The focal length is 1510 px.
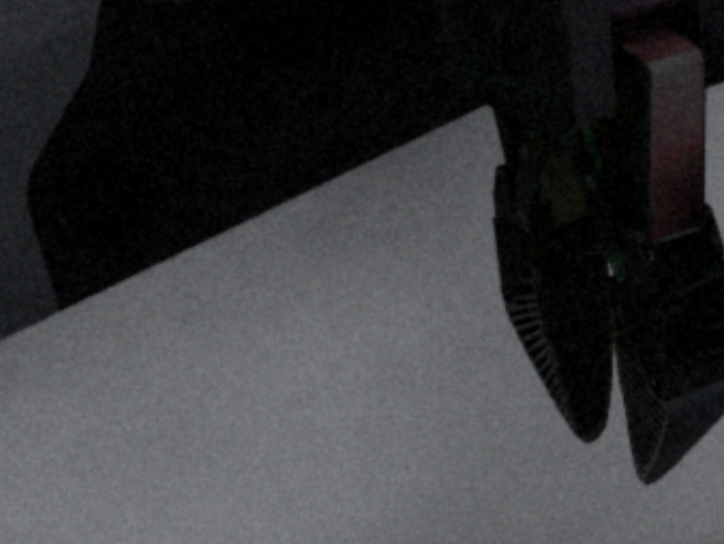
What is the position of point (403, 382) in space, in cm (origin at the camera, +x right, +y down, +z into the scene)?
(1.8, 4.7, 63.8)

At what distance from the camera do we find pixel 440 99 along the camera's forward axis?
1201mm

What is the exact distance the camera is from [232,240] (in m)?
0.689

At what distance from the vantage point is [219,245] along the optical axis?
0.690 metres

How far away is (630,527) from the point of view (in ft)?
1.915

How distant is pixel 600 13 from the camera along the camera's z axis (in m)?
0.389

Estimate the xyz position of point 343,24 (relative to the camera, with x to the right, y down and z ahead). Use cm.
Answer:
(-1.4, -20.1, 124.5)

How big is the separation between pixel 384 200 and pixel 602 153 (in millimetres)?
249

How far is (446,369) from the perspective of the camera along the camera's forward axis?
2.074 ft

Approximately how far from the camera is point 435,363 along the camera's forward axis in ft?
2.083

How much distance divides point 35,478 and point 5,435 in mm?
27

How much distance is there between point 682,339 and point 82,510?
1.122ft

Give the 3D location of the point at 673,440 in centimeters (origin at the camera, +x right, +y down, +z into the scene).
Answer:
(9.2, 5.0, 44.0)

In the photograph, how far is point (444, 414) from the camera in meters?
0.626

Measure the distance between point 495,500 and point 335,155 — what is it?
64.4cm

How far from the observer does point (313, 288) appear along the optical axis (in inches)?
26.24
